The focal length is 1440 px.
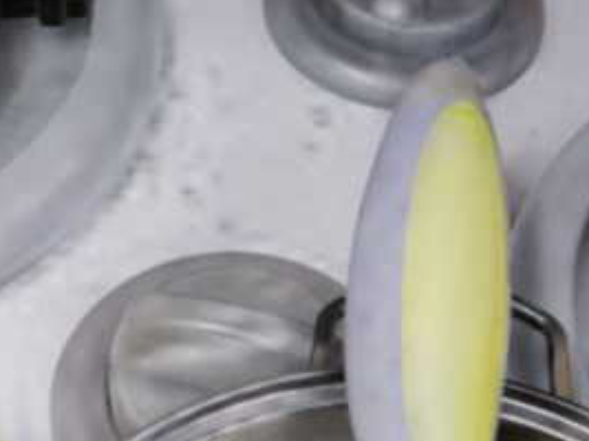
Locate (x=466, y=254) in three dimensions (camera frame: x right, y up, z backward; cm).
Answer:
(2.3, -0.5, -19.1)

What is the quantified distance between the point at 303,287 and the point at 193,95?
5.6 cm

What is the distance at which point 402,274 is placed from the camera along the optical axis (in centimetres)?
19.0

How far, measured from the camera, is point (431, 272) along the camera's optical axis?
0.189 meters

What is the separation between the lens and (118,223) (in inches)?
9.57

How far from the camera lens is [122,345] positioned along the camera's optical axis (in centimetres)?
20.9

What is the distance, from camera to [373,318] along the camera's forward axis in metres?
0.187

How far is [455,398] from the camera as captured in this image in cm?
17.9

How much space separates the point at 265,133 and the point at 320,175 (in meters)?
0.014

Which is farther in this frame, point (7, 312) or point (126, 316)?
point (7, 312)

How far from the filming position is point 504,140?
25.9 cm

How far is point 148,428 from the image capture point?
183mm

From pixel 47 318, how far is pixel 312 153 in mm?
56

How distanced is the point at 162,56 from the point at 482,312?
0.104 metres

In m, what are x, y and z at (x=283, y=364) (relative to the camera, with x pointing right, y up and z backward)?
(-0.002, -0.020, -0.203)

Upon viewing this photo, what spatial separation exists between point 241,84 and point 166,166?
0.024m

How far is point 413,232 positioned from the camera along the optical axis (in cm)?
19.3

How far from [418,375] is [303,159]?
0.262 ft

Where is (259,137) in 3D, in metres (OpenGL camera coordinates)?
(-0.006, 0.015, -0.257)
